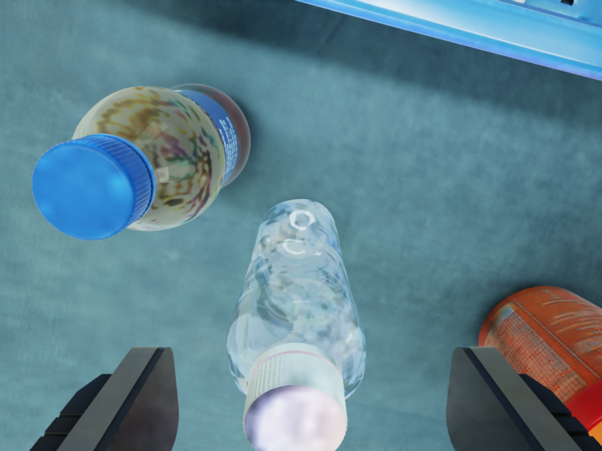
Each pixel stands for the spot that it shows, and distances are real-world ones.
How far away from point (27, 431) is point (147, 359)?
0.370m

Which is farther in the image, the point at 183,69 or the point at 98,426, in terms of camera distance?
the point at 183,69

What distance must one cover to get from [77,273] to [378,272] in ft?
0.726

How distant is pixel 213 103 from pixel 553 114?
216 millimetres

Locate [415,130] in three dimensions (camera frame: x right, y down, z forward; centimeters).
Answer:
(7.5, -6.2, 26.7)

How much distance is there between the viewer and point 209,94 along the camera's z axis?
22.1 centimetres

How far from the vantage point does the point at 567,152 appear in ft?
0.890

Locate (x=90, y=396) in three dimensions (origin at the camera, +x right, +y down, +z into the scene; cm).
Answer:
(-3.7, 3.0, 7.1)

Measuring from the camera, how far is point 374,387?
331 mm

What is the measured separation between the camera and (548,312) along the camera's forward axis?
0.266 m

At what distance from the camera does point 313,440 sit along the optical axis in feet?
0.402

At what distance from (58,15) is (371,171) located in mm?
216

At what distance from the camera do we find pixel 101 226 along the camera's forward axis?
12.0cm

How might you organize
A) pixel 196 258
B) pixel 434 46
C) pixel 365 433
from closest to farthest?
1. pixel 434 46
2. pixel 196 258
3. pixel 365 433

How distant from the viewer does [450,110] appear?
0.263 m

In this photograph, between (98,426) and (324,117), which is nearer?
(98,426)

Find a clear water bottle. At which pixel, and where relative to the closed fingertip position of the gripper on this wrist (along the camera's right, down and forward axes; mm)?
(286, 295), offset (-8, -9, 63)

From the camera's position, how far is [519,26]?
151 millimetres
